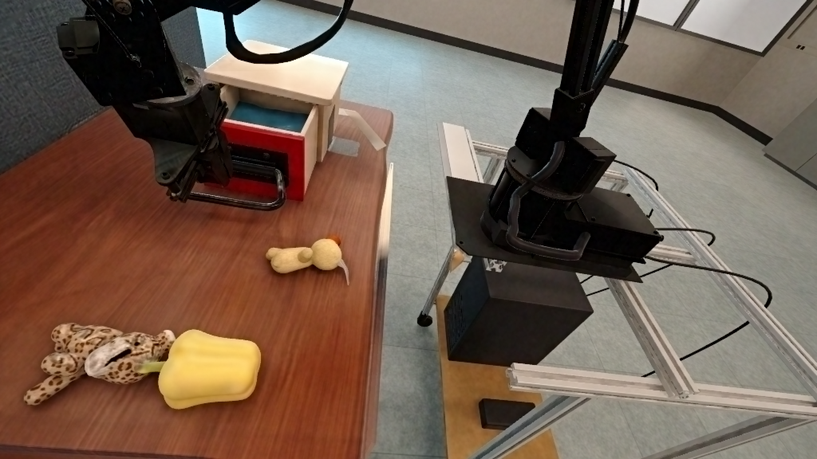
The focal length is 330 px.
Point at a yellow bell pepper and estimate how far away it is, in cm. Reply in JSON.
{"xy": [195, 358], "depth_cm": 21.8}
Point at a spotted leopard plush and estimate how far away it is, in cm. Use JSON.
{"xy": [92, 345], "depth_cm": 22.4}
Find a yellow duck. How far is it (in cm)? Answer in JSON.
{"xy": [326, 250], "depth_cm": 32.5}
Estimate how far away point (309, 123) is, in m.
0.385
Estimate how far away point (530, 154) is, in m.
0.382
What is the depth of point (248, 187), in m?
0.395
